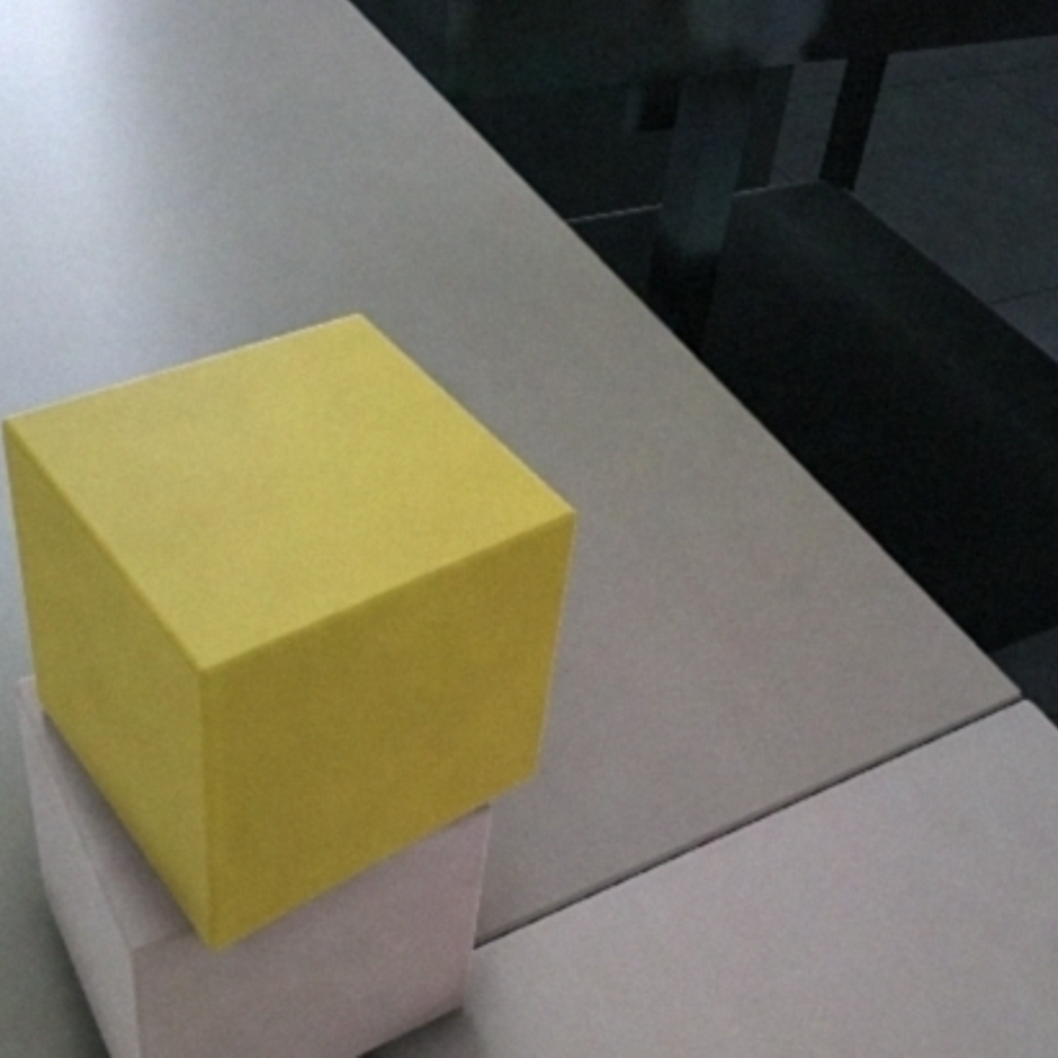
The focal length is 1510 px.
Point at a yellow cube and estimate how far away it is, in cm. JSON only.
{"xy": [346, 686], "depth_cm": 20.7}
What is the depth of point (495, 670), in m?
0.231
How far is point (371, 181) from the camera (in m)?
0.527
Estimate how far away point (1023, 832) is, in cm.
34.6
